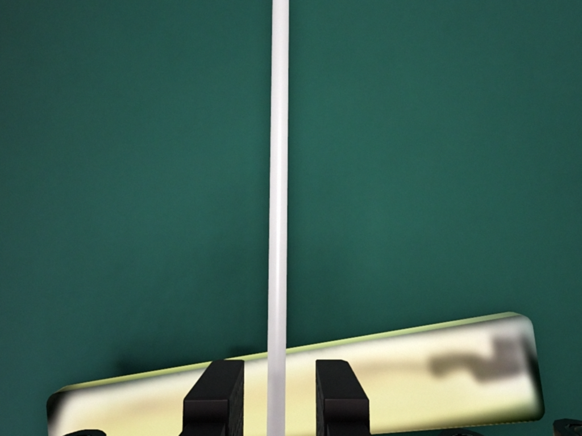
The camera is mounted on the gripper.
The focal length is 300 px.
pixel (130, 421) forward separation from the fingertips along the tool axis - 0.5 inches
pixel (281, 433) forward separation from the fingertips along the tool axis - 0.3 inches
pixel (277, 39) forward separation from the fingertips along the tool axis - 0.3 inches
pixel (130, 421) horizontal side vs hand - left
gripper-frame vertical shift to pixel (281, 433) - down 0.4 inches
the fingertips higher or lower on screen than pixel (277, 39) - lower
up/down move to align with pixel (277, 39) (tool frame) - up 3.6 inches
